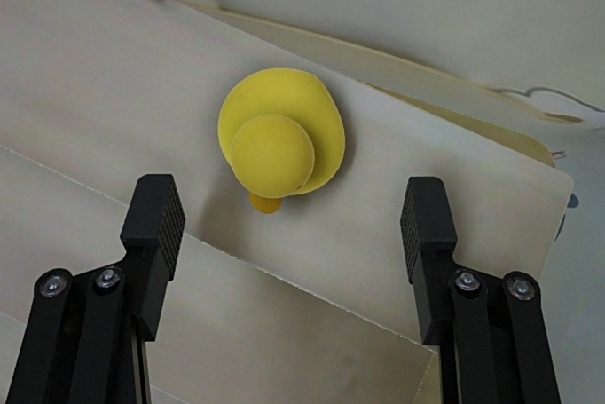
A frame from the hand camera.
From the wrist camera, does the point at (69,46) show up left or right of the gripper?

left

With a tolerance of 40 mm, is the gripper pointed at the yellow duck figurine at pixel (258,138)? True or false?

True.

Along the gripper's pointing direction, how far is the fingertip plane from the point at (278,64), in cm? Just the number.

5.2

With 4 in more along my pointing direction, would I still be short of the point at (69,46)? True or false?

False.

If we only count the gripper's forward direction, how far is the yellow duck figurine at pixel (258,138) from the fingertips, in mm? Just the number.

9

